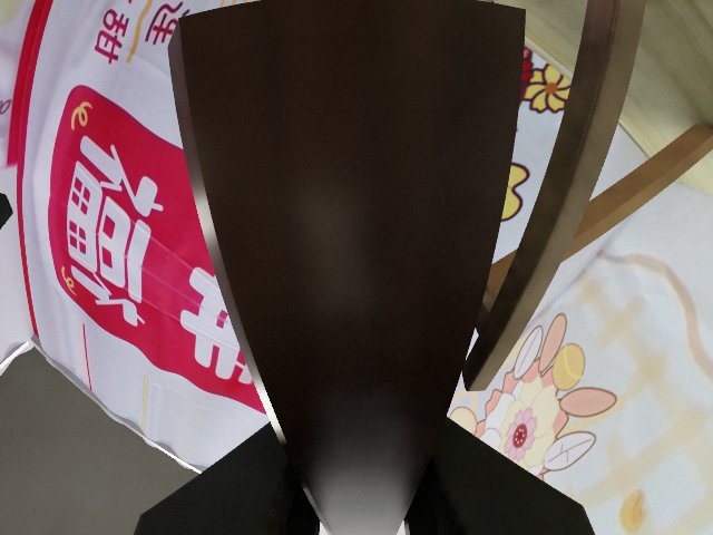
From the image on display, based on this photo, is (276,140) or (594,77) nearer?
(276,140)

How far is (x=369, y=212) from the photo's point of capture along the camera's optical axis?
0.86 inches

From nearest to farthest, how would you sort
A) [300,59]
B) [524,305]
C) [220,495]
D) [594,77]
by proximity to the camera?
[300,59], [220,495], [594,77], [524,305]

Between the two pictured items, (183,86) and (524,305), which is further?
(524,305)

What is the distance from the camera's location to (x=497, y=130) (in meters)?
0.019

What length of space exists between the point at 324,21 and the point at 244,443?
6.8 cm

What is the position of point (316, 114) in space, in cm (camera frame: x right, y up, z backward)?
(-0.2, 0.9, -1.8)

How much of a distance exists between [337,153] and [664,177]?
0.758 ft

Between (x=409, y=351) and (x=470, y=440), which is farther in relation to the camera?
(x=470, y=440)

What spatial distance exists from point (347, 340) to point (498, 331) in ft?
0.466

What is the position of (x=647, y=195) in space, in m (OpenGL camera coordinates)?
(0.176, 0.043, -0.150)

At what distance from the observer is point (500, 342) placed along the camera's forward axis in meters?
0.152

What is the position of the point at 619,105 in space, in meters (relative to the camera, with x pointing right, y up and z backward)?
(0.084, 0.052, -0.077)

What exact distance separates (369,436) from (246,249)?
0.029 metres

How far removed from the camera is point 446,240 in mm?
23

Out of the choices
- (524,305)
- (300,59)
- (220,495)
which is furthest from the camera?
(524,305)

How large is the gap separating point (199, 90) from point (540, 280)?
0.139m

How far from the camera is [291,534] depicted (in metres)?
0.071

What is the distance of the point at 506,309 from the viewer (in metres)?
0.145

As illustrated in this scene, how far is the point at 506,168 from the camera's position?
2.0 centimetres

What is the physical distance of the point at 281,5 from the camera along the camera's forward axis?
0.047 ft

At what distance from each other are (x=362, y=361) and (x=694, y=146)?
0.255 meters

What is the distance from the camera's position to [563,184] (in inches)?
3.99
